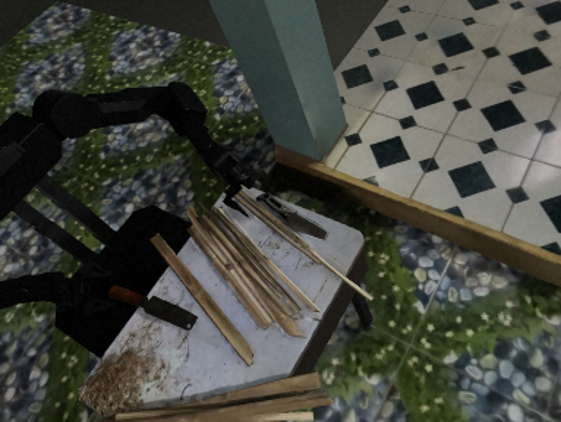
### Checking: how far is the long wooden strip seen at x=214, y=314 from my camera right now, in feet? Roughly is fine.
5 feet

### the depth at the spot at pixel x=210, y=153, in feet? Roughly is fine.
5 feet

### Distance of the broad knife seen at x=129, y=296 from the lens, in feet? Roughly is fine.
5 feet

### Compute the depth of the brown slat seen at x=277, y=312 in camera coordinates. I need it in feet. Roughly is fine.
5 feet

